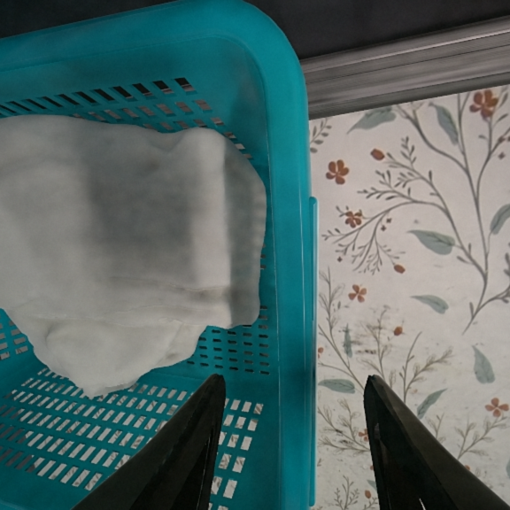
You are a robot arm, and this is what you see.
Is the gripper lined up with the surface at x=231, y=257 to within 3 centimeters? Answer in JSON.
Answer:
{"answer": false}
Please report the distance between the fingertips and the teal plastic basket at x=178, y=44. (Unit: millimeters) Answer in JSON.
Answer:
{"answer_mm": 130}
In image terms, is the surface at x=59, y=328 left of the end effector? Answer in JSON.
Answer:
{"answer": true}
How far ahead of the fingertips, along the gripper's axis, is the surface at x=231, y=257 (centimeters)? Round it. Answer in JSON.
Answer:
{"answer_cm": 8}
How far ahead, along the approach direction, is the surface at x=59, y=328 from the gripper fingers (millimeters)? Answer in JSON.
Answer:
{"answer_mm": 73}
